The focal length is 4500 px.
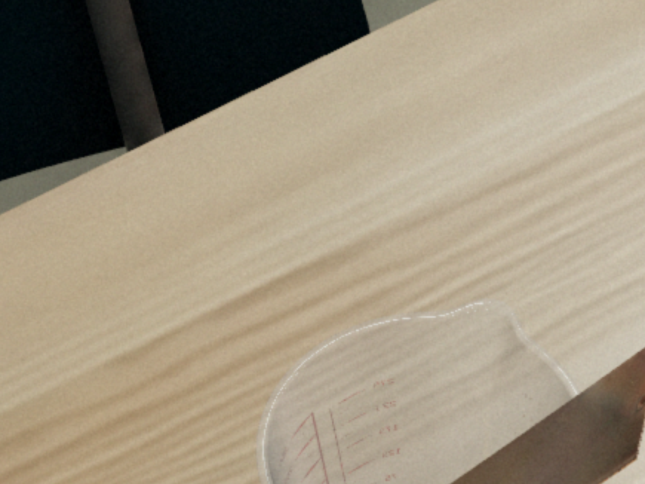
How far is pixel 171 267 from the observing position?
1426 mm

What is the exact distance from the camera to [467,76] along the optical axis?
1471 mm

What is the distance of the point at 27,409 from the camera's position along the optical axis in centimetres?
139.3

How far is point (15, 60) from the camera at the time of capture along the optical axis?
173.5 centimetres

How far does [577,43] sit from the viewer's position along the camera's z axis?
4.846 ft

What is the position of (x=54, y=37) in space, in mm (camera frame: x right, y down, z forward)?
(-103, -79, 1735)

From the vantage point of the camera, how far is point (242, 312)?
141.3 cm

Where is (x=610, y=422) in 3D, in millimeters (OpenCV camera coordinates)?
(79, 50, 1239)

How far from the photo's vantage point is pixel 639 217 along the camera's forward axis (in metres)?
1.43

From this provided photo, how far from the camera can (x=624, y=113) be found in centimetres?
145.6

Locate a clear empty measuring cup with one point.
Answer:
(451, 388)

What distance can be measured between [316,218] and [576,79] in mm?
101
